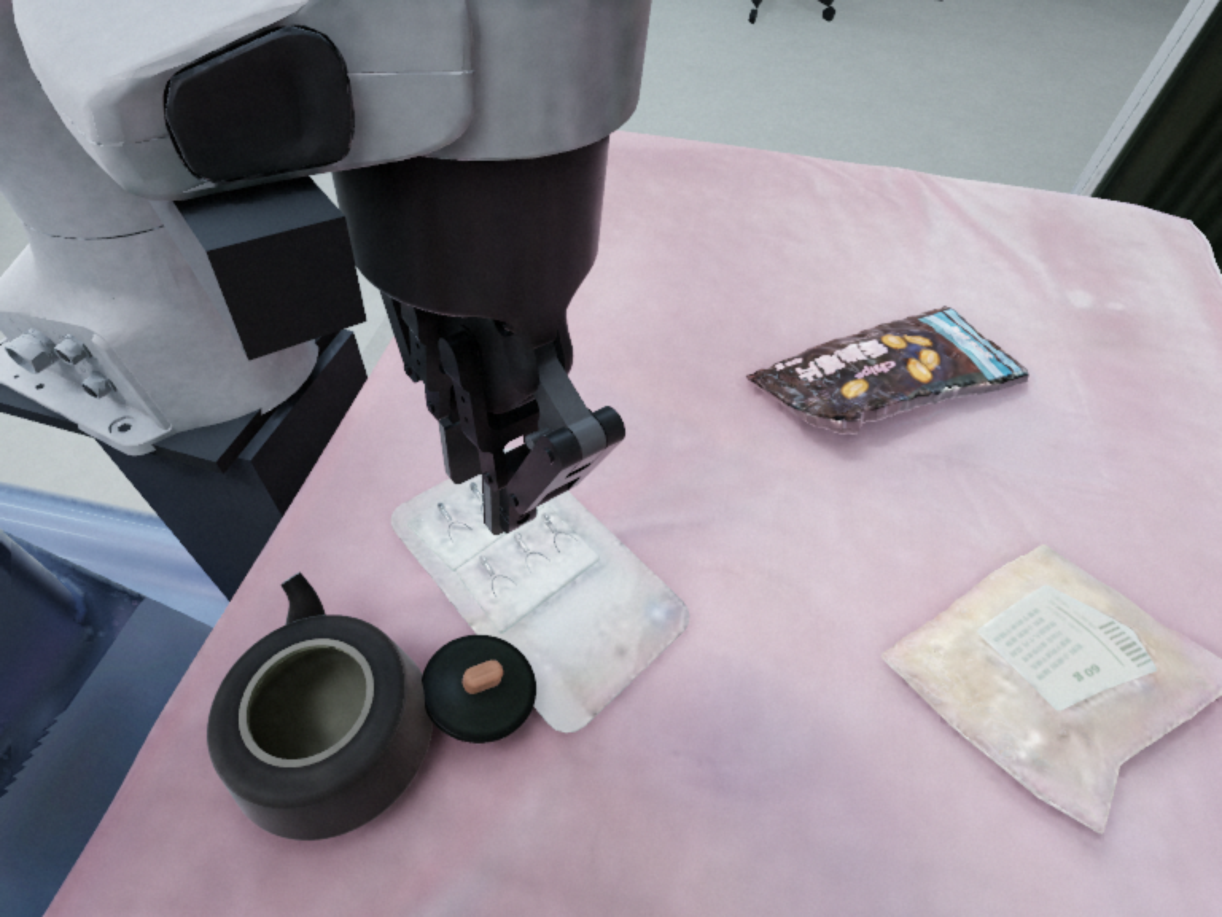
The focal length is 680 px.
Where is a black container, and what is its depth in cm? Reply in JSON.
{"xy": [307, 745], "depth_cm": 34.5}
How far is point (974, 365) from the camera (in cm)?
52.3
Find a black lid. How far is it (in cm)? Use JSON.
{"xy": [478, 683], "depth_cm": 34.1}
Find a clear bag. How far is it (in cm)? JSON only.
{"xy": [1076, 707], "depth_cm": 36.4}
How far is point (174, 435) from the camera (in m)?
0.455
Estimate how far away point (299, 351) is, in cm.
49.4
